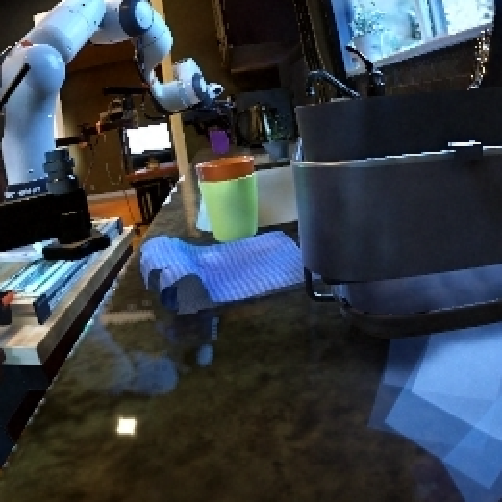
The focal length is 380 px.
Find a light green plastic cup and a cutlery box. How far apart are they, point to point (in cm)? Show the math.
Light green plastic cup: at (225, 206), depth ≈ 46.5 cm
Cutlery box: at (441, 118), depth ≈ 17.0 cm
Difference in the image plane ≈ 11.4 cm
Depth difference = 46.5 - 17.0 = 29.5 cm
Straight-line distance = √(difference in the image plane² + depth difference²) = √(11.4² + 29.5²) = 31.6 cm
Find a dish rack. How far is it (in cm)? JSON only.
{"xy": [389, 235], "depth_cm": 19.0}
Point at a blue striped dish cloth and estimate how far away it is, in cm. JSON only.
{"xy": [218, 266], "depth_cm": 40.6}
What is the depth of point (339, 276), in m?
0.208
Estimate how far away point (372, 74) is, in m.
0.820
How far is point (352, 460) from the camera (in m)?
0.135
